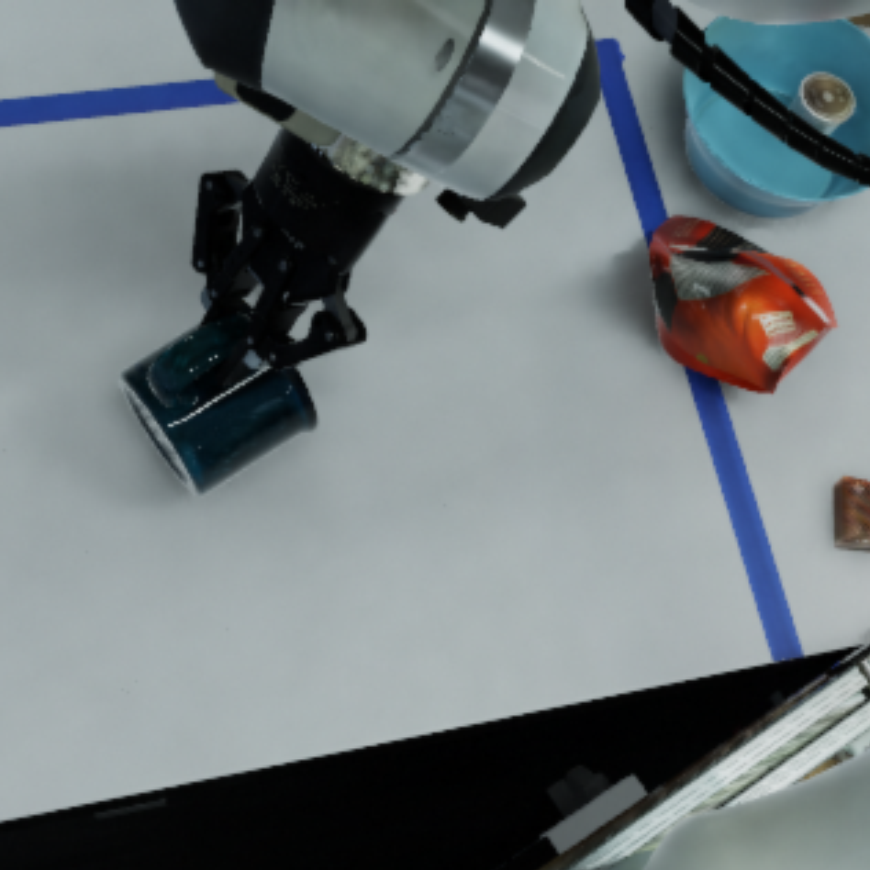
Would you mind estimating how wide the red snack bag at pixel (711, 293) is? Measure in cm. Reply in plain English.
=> Close to 13.0 cm.
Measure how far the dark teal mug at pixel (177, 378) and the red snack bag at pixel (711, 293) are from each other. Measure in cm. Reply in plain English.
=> roughly 38.8 cm
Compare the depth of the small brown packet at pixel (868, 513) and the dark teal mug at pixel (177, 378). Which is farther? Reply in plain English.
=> The small brown packet, I'd say.
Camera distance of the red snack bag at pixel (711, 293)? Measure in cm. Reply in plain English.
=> 92.2 cm or so.
